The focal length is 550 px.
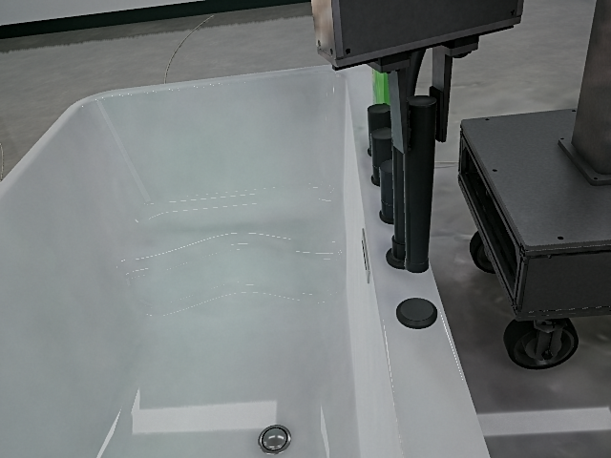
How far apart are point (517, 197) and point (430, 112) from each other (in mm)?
626

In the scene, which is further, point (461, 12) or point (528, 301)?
point (528, 301)

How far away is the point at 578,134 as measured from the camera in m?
1.10

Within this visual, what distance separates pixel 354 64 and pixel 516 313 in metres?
0.73

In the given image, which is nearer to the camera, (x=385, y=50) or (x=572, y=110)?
(x=385, y=50)

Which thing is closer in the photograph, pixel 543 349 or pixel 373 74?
pixel 373 74

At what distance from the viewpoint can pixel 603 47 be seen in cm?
96.8

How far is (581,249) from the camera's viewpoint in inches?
35.71

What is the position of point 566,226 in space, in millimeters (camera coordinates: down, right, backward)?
(-4, 448, -936)

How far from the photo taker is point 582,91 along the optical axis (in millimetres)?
1066

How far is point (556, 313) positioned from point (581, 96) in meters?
0.43

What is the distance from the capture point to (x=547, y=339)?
110.7 cm

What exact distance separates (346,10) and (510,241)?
90.8 cm

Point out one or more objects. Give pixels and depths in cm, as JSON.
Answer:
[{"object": "hand shower", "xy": [426, 122], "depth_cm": 47.5}]

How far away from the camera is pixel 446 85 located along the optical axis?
0.47 m

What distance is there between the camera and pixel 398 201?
0.65 meters

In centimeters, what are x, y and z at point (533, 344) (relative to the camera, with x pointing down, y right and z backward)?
(24.3, 47.8, -114.4)

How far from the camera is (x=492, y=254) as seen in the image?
1.14 m
